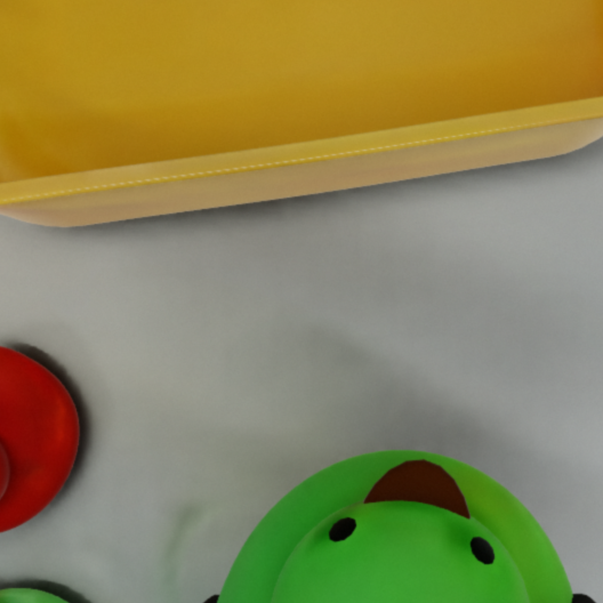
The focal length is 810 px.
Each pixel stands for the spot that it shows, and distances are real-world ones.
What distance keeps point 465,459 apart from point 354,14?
0.147m

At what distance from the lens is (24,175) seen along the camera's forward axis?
266mm

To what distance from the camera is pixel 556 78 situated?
255 mm

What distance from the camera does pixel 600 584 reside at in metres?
0.228

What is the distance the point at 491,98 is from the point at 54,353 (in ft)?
0.518

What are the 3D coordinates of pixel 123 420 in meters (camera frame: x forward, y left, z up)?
(0.252, 0.052, -0.036)

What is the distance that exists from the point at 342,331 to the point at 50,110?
0.381ft

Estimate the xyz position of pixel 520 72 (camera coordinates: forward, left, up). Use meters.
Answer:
(0.256, -0.071, 0.074)

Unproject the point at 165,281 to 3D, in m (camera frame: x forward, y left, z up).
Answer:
(0.258, 0.041, 0.006)

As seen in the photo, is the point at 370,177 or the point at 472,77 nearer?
the point at 370,177

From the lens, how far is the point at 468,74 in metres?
0.258

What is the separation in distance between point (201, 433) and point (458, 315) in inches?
3.38

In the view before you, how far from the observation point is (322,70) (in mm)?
263

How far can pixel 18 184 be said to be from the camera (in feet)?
0.646

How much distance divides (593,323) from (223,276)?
0.116m

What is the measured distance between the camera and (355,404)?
245 millimetres

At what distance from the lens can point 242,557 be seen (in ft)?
0.344

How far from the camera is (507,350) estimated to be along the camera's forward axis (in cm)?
24.3

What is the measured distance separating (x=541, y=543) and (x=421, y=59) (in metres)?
0.194
